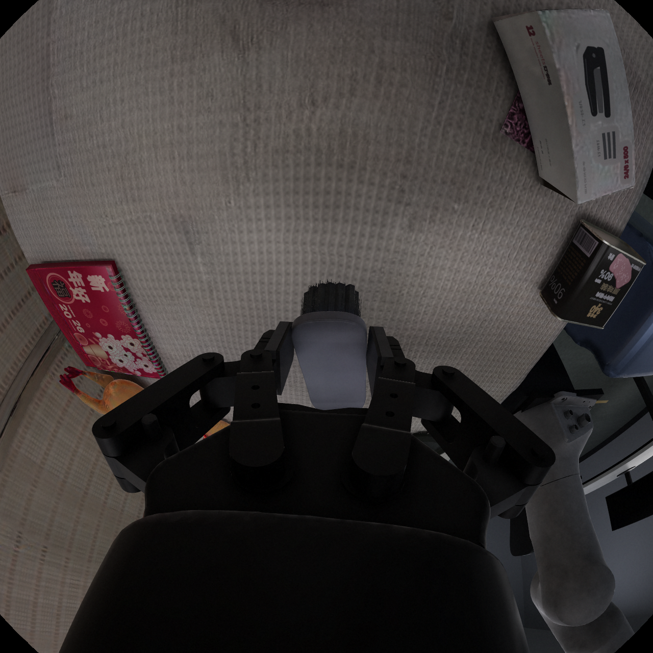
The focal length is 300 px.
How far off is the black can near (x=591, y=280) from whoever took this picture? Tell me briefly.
Close to 19.3 cm.
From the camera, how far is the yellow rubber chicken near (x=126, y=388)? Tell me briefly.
About 40.1 cm from the camera.
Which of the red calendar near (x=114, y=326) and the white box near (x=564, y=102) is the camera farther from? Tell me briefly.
The red calendar is the more distant one.
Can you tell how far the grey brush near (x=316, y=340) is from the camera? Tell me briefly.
15.0 cm.
